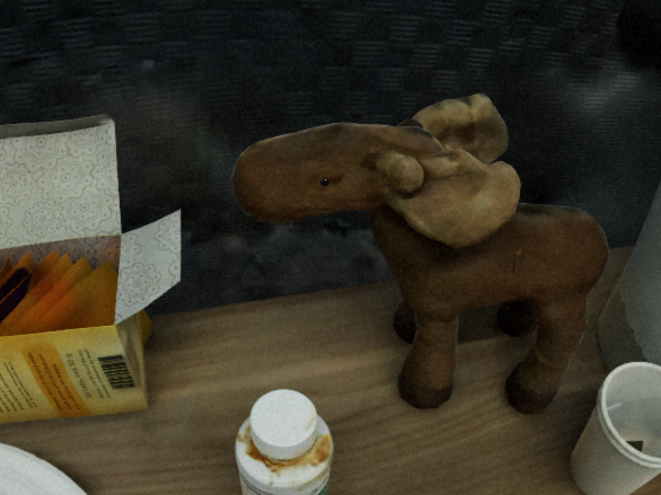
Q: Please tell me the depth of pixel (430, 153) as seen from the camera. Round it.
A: around 0.24 metres
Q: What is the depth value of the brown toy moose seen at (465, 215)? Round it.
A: around 0.25 metres
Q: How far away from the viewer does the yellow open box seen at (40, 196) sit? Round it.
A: around 0.32 metres
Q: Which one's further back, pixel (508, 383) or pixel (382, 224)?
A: pixel (508, 383)
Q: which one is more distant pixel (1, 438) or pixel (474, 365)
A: pixel (474, 365)
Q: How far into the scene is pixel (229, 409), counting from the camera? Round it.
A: around 0.33 metres
